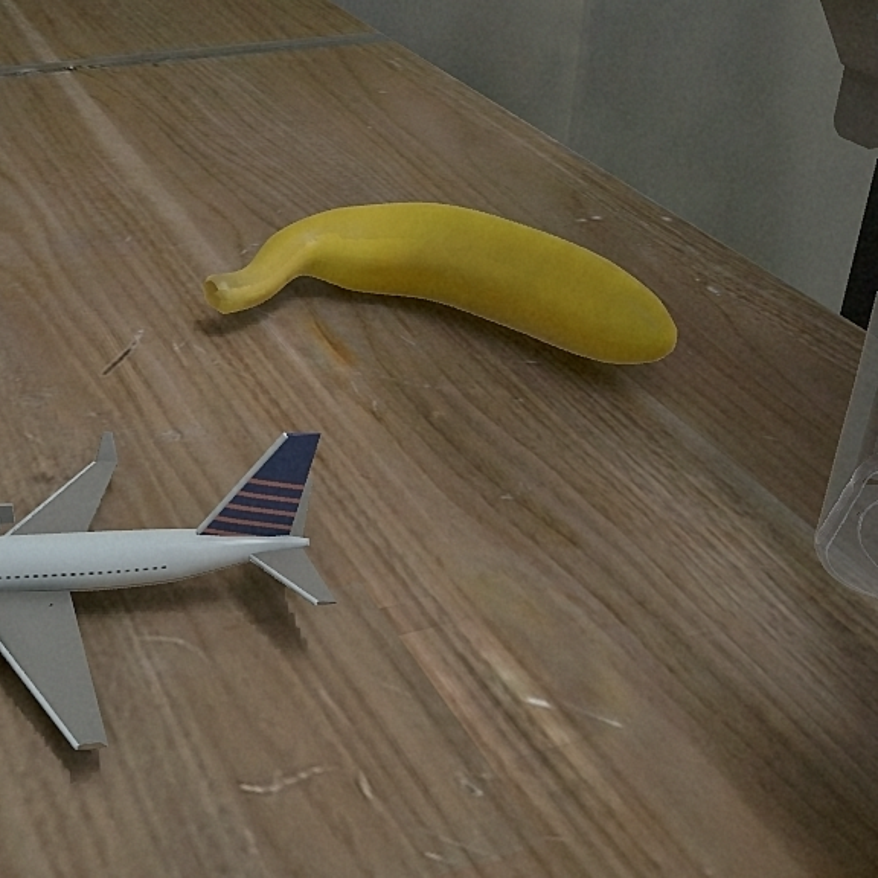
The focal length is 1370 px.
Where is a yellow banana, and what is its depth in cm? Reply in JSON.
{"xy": [579, 316], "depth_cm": 48.0}
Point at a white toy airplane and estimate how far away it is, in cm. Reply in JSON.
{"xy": [12, 567], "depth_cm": 35.7}
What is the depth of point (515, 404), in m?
0.474
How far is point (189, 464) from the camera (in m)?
0.438
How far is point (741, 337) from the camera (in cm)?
52.0
